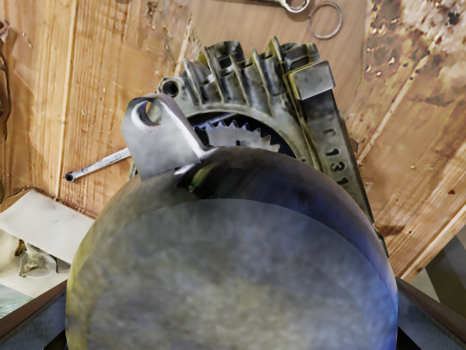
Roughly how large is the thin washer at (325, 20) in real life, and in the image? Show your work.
Physical span ≈ 2.4 cm
Endpoints: (313, 7), (336, 31)
Apparent span = sqrt((336 - 313)^2 + (31 - 7)^2) = 33 px
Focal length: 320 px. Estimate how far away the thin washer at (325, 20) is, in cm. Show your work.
Distance from the camera = focal length * physical span / apparent span = 320 * 2.4 / 33 = 23.3 cm
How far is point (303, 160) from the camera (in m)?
0.153
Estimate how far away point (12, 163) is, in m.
0.360
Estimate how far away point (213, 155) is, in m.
0.079
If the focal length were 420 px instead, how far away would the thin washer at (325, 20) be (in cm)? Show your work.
Distance from the camera = focal length * physical span / apparent span = 420 * 2.4 / 33 = 30.5 cm
